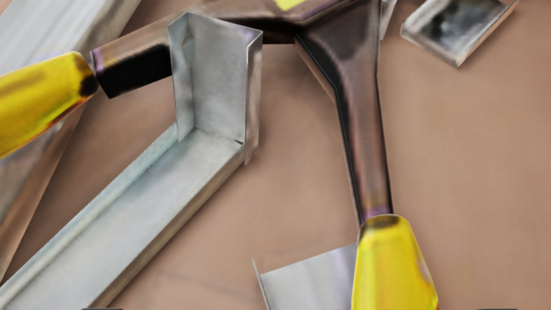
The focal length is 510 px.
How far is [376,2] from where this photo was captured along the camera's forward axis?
0.750 ft

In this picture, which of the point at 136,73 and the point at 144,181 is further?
the point at 144,181

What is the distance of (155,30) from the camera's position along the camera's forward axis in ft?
0.684

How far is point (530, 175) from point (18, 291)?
0.221 m

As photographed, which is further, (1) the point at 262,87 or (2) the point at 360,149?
(1) the point at 262,87

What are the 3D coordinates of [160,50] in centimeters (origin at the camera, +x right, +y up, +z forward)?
(-4.6, 4.2, 20.5)

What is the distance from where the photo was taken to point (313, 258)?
206 millimetres

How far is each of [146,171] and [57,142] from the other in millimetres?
44

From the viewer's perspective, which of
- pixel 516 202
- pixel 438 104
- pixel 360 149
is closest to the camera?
pixel 360 149

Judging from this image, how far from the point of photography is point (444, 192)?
218 mm

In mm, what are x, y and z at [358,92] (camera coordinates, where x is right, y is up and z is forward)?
(33, 25, 204)

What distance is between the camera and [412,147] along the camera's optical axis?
231 millimetres

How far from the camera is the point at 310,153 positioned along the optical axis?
0.765ft

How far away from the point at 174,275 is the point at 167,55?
0.090 m

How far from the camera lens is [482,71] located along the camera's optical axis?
25.0 centimetres

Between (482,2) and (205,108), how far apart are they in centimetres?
16.0

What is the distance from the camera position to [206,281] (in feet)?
0.676
